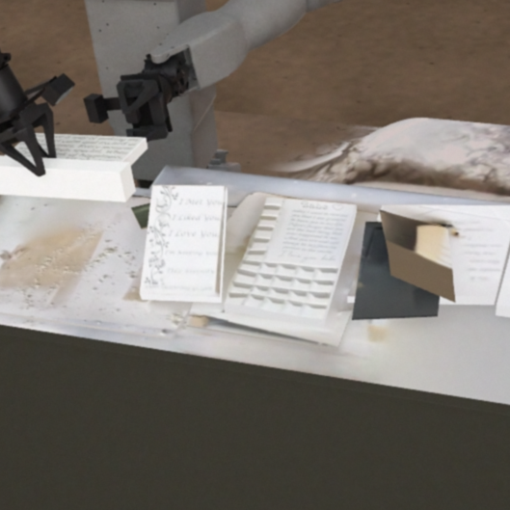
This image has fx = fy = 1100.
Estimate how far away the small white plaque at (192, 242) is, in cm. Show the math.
Physical size ≈ 11.9 cm
Edges: (146, 240), (224, 245)
Size in pixels = √((224 - 146)² + (245 - 240)²) = 78 px
Depth = focal length × physical size / size in pixels = 1100 × 11.9 / 78 = 167.8 cm
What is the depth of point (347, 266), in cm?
166.5
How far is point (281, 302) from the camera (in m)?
1.581
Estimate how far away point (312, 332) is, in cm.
155.1
